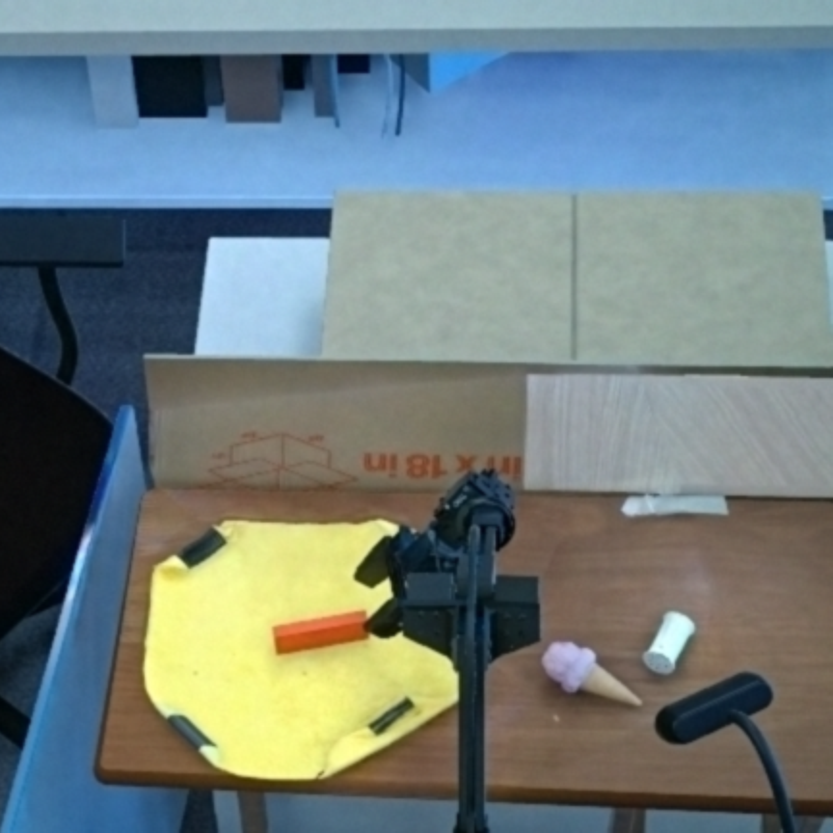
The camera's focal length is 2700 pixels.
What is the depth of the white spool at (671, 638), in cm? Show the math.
Actual size ≈ 5.6 cm
Endpoints: (655, 670), (683, 615)
Size in the image = sqrt((683 - 655)^2 + (670 - 615)^2) = 62 px
Distance = focal length * actual size / size in the image = 2700 * 5.6 / 62 = 243.9 cm
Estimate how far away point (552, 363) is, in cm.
248.1
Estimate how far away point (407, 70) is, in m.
3.35
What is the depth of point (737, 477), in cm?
254.0
